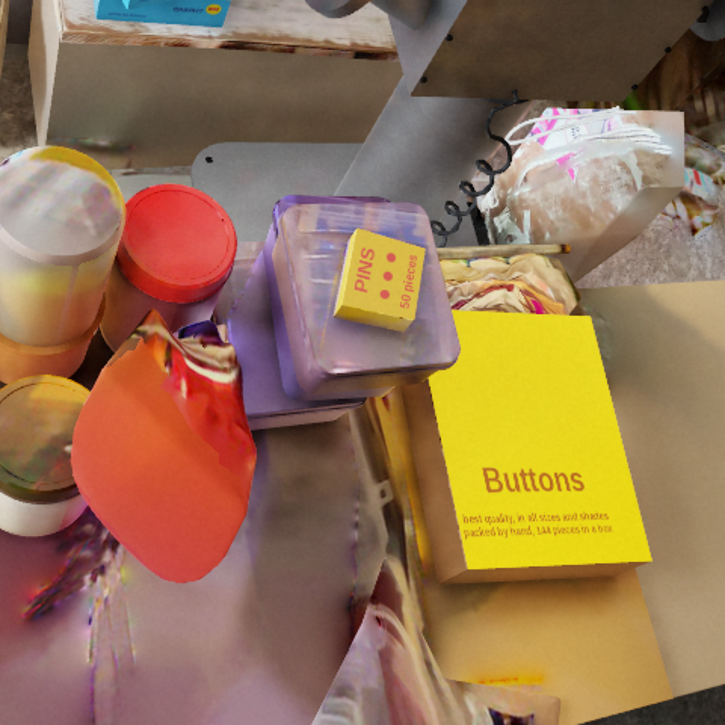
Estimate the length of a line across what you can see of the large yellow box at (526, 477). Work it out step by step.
True size ≈ 27.9 cm
Opposite edges: (495, 312), (546, 578)
Size in pixels = √((546 - 495)² + (578 - 312)²) = 271 px
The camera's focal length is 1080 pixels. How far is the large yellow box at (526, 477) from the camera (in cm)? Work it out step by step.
Distance from the camera = focal length · true size / size in pixels = 1080 · 27.9 / 271 = 111.2 cm
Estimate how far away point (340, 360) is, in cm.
88.4
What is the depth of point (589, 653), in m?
1.114
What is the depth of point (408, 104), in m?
1.381
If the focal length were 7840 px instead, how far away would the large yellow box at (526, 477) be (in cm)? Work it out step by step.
Distance from the camera = focal length · true size / size in pixels = 7840 · 27.9 / 271 = 807.1 cm
